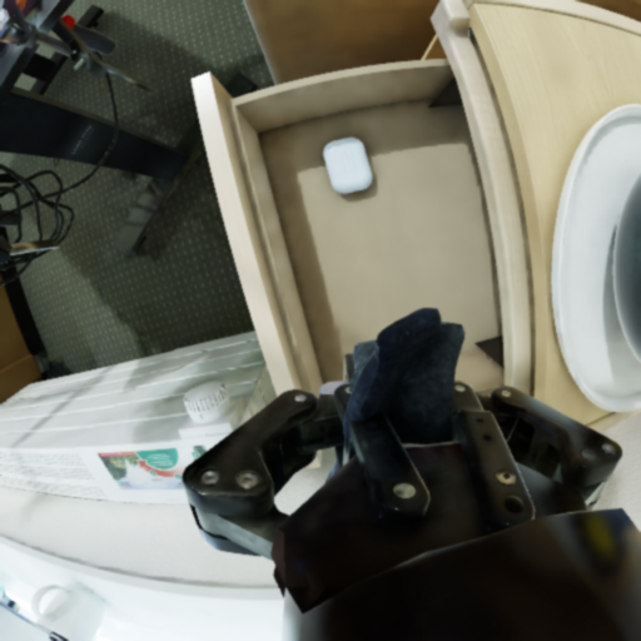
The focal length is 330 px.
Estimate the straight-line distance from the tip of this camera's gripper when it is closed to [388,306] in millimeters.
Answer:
223

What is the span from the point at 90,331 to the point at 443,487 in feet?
4.14

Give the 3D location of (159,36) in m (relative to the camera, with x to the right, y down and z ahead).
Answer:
(-0.522, -0.920, 0.712)

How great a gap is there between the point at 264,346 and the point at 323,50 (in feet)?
1.29

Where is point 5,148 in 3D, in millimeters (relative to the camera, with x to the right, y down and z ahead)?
(-409, -223, 251)

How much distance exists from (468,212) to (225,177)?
27.0 centimetres

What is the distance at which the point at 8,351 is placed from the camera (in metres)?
0.82

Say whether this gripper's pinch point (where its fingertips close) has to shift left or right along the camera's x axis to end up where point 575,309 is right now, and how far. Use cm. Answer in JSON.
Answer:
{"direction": "right", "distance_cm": 15.1}

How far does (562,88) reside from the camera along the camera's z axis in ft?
0.50

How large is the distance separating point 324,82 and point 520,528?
1.019 feet

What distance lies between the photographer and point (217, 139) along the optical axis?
23.2 centimetres

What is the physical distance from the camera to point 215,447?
0.09 meters

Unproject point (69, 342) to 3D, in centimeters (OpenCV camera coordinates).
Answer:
(-95.6, 8.3, 101.8)

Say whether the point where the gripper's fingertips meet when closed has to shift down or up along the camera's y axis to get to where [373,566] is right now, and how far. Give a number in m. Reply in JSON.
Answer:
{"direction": "down", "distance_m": 0.023}

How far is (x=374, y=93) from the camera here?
28.1 centimetres

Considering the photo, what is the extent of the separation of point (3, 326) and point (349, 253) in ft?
4.16

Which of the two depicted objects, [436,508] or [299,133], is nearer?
[436,508]

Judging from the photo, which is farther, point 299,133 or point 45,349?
point 45,349

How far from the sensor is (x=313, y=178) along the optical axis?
345 millimetres

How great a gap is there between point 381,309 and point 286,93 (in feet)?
0.83

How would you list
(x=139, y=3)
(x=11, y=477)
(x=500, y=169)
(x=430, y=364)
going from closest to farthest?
(x=430, y=364)
(x=500, y=169)
(x=11, y=477)
(x=139, y=3)

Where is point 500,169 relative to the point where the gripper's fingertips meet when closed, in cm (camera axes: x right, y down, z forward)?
(9.9, -13.6, 3.6)

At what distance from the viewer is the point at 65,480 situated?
437 mm

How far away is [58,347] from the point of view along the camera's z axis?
3.368ft

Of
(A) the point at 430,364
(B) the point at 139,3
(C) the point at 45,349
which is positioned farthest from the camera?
(C) the point at 45,349

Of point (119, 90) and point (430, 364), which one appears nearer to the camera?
point (430, 364)

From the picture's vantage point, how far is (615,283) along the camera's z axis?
16.0 cm
